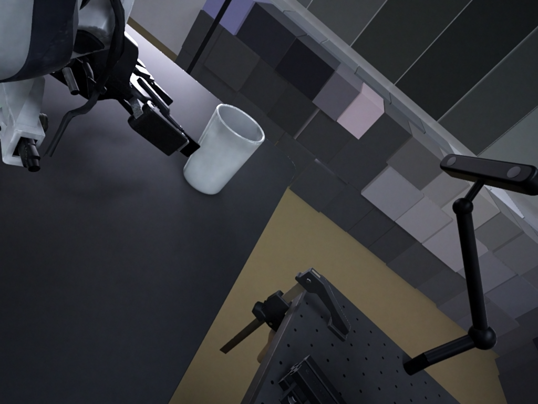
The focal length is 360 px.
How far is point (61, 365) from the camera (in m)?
0.302
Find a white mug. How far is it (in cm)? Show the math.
Pixel: (211, 175)
Edges: (202, 193), (245, 113)
Span in pixels = sqrt((245 - 202)^2 + (193 - 113)^2) = 91 px
Real span: about 14.4 cm
Depth = focal length * real span / span in pixels = 360 * 14.4 / 91 = 57.0 cm
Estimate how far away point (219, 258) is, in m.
0.498
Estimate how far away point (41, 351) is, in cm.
30.0
